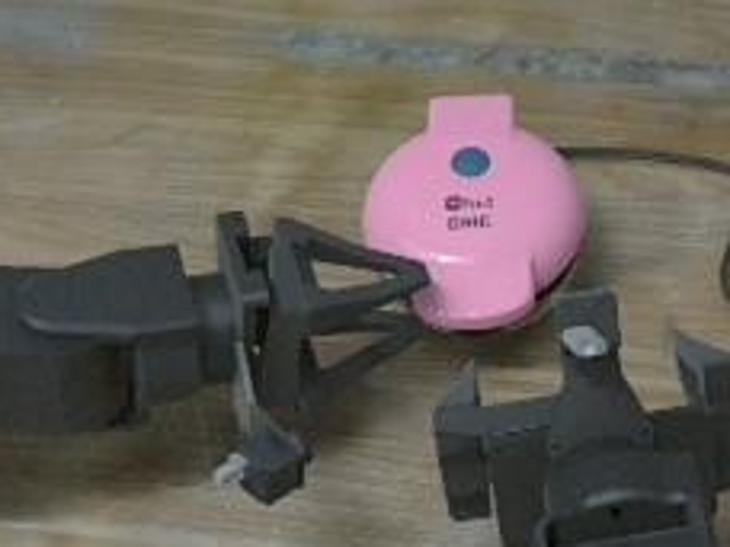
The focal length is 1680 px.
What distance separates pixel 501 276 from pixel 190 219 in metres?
0.221

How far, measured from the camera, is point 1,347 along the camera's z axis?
792 millimetres

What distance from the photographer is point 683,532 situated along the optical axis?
26.60 inches

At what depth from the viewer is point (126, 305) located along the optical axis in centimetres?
80.2

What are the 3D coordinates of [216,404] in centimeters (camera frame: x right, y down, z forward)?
(-8.1, 7.2, 93.0)

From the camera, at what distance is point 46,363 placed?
0.794 metres

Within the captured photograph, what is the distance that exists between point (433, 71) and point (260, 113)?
0.110 m

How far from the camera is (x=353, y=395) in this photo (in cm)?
92.4

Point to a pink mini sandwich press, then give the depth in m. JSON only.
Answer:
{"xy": [465, 183], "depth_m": 0.907}

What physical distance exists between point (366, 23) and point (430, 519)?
1.187 ft

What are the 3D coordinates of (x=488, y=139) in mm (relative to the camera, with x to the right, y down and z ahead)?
(68, -74, 925)

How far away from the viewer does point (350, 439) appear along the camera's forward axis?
2.975 ft

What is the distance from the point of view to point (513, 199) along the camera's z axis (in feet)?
2.943

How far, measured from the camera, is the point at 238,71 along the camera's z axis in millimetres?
1077

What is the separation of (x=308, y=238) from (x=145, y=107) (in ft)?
0.863
